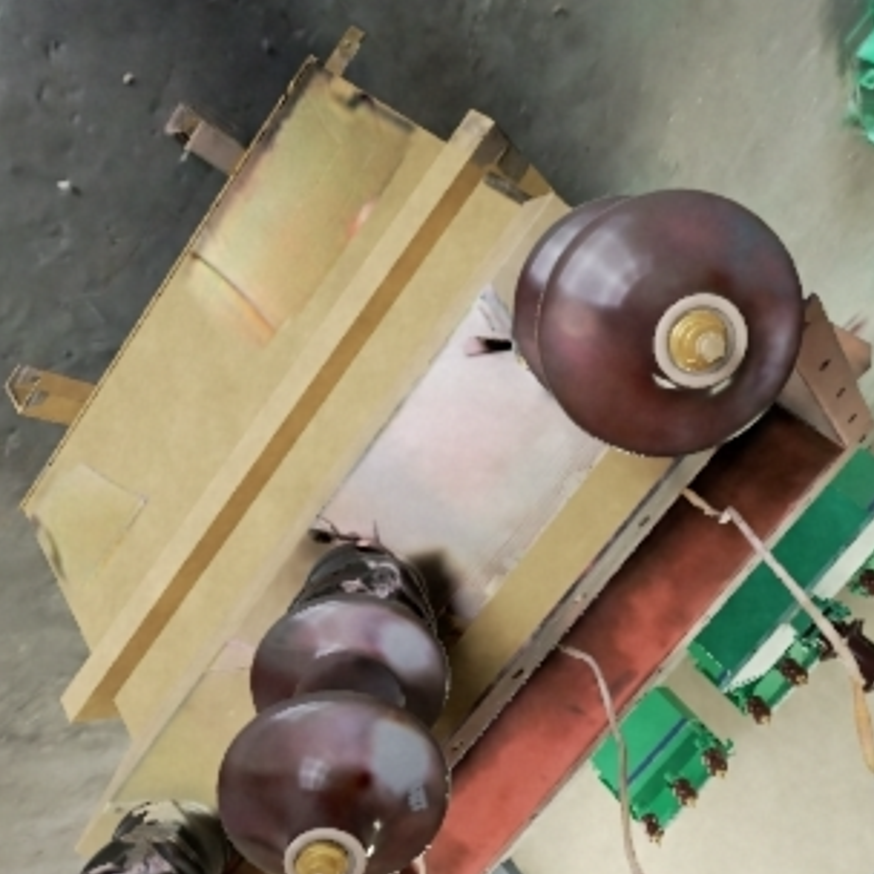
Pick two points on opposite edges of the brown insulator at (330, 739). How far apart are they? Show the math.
Real size: about 11.7 cm
Edge pixels: (253, 716), (451, 777)
Size in pixels = sqrt((451 - 253)^2 + (777 - 716)^2) = 207 px
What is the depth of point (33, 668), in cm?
137.8
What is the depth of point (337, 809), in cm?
38.5
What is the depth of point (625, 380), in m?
0.36
